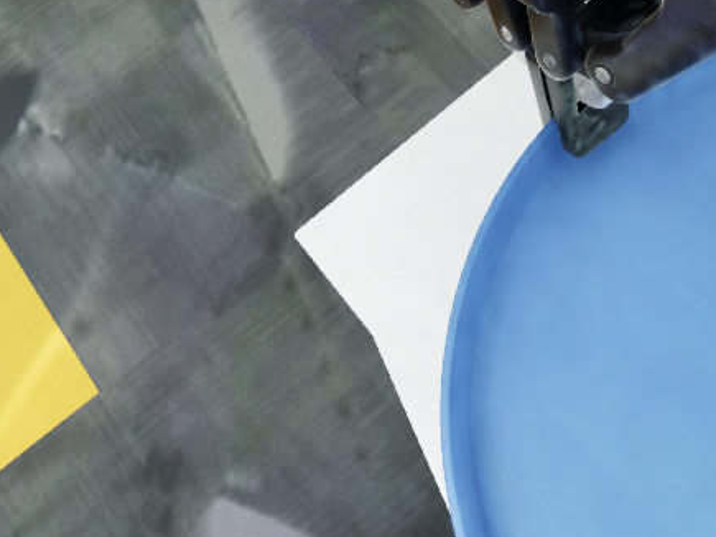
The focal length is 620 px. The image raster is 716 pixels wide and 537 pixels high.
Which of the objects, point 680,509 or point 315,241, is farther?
point 315,241

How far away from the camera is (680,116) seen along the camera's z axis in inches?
7.31

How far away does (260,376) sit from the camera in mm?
1356

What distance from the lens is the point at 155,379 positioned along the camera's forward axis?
1389mm

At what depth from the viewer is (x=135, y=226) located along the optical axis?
1451 mm

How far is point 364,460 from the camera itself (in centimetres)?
129.8

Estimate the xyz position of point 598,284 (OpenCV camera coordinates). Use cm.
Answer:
(7.2, 0.5, 18.4)

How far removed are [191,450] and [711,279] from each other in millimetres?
1312

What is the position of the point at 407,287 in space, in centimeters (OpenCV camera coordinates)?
(2.2, 0.8, 28.0)

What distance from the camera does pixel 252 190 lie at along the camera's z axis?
142.4cm

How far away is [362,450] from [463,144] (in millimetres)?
1103

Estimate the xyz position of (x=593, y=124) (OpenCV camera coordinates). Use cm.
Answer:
(6.8, -4.1, 17.3)

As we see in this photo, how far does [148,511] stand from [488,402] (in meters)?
1.335

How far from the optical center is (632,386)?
180mm

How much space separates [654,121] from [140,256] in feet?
4.527

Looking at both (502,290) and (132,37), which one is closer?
(502,290)

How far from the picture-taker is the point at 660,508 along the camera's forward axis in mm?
175

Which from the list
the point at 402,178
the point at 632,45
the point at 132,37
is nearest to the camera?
the point at 632,45

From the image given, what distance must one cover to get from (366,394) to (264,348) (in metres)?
0.241

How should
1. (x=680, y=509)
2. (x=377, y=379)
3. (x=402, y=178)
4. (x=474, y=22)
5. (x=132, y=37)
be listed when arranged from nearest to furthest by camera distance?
(x=680, y=509), (x=402, y=178), (x=377, y=379), (x=474, y=22), (x=132, y=37)

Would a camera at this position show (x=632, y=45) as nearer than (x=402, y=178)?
Yes

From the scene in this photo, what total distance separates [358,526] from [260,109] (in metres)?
0.929

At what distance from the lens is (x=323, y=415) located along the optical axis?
1324 mm
